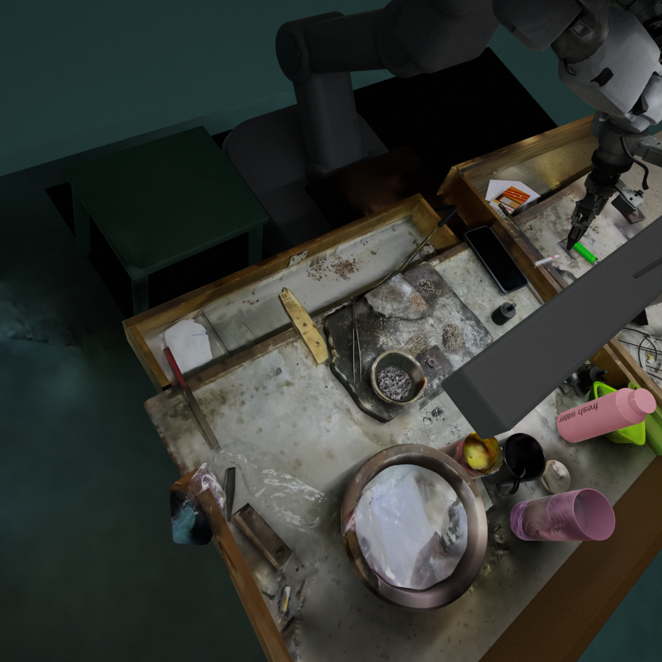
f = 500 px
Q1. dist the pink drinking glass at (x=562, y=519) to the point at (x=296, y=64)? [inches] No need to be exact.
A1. 52

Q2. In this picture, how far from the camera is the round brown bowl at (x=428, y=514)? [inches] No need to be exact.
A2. 30

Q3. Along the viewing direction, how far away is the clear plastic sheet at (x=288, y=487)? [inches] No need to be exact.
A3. 31

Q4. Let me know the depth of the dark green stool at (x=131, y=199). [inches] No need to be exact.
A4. 51

